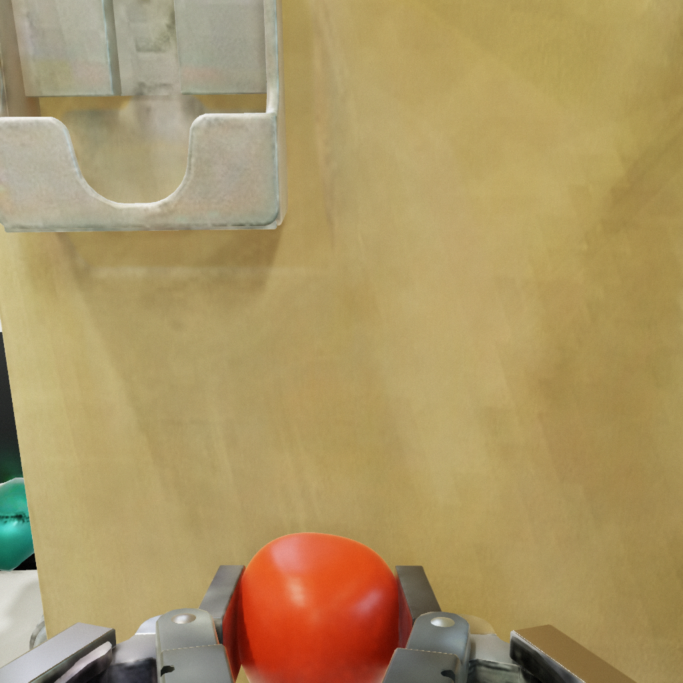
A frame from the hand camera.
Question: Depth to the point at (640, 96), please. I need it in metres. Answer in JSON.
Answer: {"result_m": 0.211}

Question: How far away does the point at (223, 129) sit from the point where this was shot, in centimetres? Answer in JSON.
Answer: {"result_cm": 18.0}

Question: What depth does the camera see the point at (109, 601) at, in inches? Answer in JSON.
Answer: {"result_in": 10.2}

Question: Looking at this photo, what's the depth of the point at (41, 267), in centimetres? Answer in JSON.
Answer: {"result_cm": 22.3}

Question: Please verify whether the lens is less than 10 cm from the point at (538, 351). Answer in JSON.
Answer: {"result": false}

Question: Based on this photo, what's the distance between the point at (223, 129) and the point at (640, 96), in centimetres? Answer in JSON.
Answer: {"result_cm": 11.4}

